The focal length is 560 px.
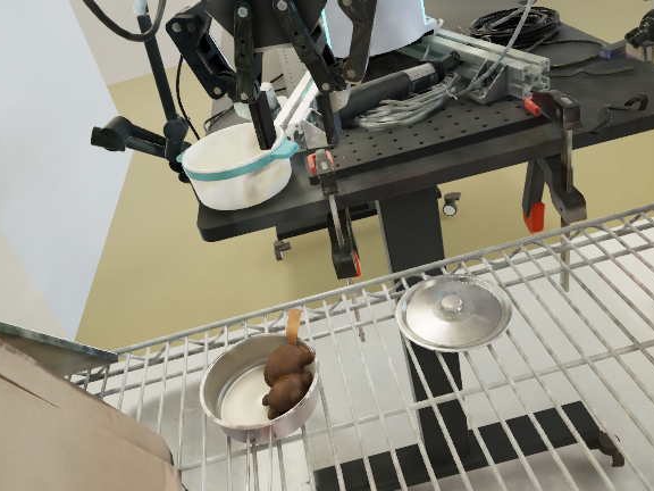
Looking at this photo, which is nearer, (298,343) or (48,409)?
(48,409)

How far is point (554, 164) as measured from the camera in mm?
654

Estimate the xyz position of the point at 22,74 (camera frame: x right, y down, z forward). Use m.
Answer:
(-1.067, -0.599, 1.903)

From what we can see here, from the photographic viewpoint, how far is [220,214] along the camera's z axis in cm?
65.8

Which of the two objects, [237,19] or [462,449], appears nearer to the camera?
[237,19]

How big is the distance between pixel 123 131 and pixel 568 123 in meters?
0.53

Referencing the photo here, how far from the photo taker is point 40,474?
308mm

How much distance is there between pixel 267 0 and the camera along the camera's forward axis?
33.8cm

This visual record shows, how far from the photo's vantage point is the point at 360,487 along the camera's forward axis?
105.8cm

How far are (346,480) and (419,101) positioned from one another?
72.8cm

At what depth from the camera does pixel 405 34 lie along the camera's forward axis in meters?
0.82

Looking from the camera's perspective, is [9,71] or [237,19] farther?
[9,71]

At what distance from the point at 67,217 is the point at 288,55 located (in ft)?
4.07

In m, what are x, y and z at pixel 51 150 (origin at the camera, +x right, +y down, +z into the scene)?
(-0.999, -0.344, 1.978)

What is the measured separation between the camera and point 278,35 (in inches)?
13.80

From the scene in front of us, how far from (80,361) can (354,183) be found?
346 mm

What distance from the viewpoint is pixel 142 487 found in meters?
0.37
